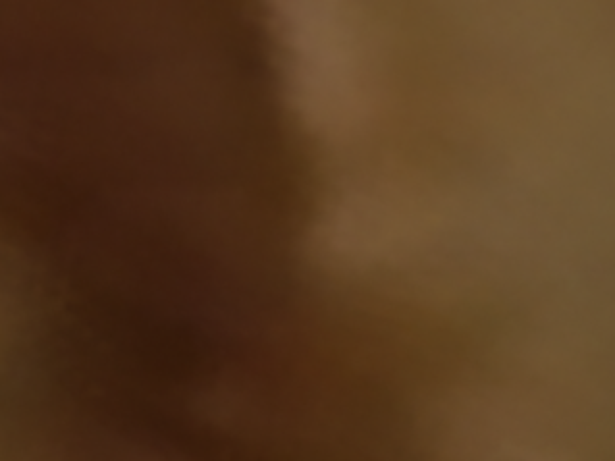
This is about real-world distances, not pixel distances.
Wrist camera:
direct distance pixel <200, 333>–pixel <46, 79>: 0.6 inches
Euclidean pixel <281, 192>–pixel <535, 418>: 0.7 inches
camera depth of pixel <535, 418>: 3.0 inches
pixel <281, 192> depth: 2.8 inches
